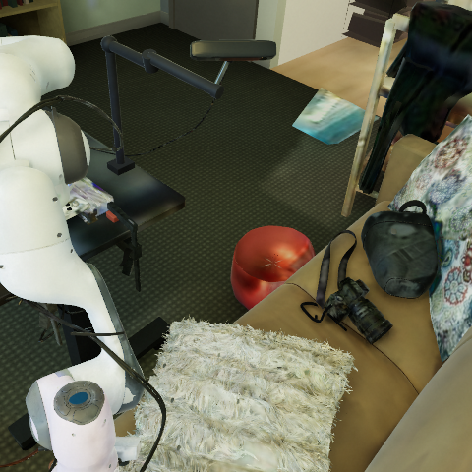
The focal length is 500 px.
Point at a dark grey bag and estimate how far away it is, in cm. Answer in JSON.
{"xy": [410, 260], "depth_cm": 145.1}
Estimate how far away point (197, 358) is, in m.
1.120
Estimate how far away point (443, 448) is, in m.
0.805
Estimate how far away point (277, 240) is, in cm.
207.2
